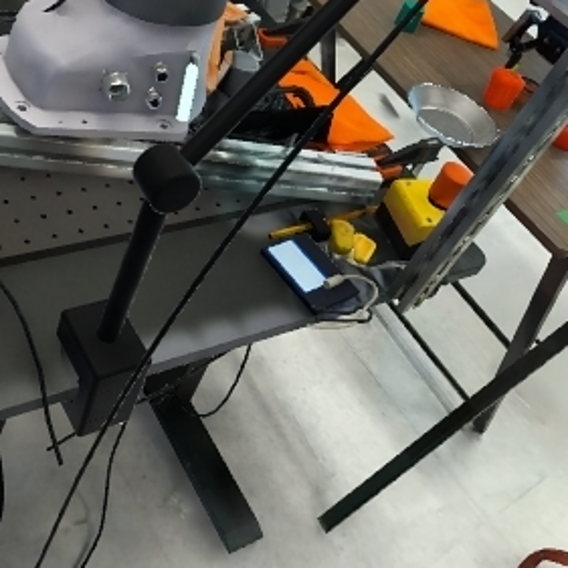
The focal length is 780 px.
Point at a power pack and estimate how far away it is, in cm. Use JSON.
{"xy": [312, 267], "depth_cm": 78.0}
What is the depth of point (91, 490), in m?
1.30
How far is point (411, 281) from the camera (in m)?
0.78
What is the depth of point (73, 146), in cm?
72.6
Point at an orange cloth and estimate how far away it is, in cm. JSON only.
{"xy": [465, 17], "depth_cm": 135.9}
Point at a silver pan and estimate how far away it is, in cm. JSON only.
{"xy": [425, 100], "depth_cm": 111.5}
